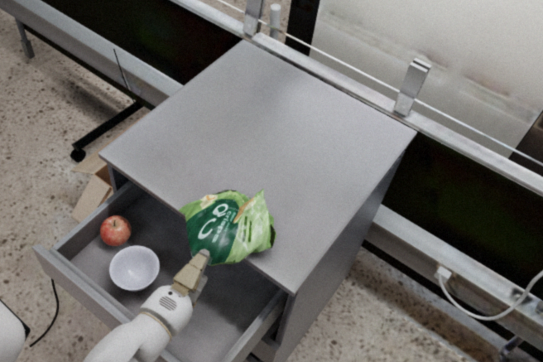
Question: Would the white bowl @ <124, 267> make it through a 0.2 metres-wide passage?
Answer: yes

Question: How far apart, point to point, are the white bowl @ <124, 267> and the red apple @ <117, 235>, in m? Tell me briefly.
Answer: Somewhere around 0.08 metres.

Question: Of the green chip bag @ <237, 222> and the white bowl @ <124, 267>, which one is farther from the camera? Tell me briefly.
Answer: Probably the white bowl.

